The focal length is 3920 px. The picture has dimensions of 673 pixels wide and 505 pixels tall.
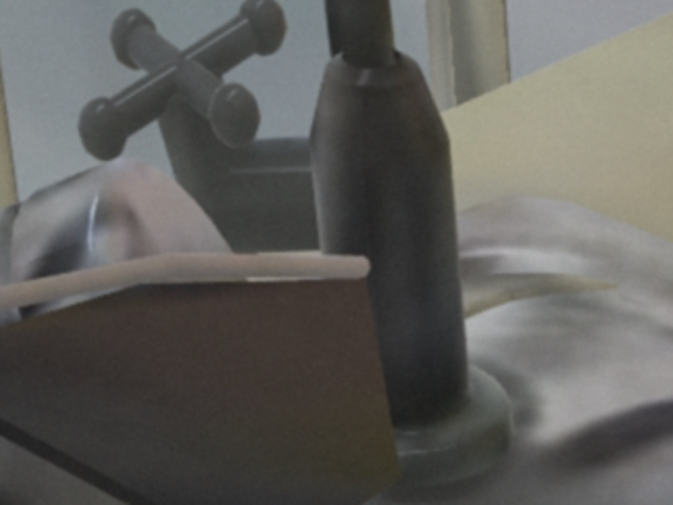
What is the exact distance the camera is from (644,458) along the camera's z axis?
569 millimetres

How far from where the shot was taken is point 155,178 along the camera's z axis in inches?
19.09

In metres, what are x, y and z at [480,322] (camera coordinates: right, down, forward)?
(0.022, 0.011, 0.610)

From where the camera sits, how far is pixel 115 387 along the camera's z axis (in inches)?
16.45

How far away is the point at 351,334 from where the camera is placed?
0.46m

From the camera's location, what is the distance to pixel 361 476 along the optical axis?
45.6cm

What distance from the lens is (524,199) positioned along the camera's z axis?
637 mm

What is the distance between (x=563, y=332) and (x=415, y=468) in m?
0.05

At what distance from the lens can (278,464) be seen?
1.450ft

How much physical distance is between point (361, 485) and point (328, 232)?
10.4 centimetres

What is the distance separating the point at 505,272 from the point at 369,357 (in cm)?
15.9

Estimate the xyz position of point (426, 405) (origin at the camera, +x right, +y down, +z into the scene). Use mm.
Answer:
(13, 22, 563)

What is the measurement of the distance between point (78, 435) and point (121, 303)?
0.064ft

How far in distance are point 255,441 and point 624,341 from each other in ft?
0.56

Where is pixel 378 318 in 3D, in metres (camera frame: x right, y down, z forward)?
(0.006, 0.009, 0.556)

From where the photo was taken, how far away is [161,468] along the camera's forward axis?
16.75 inches

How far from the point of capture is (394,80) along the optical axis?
0.54m
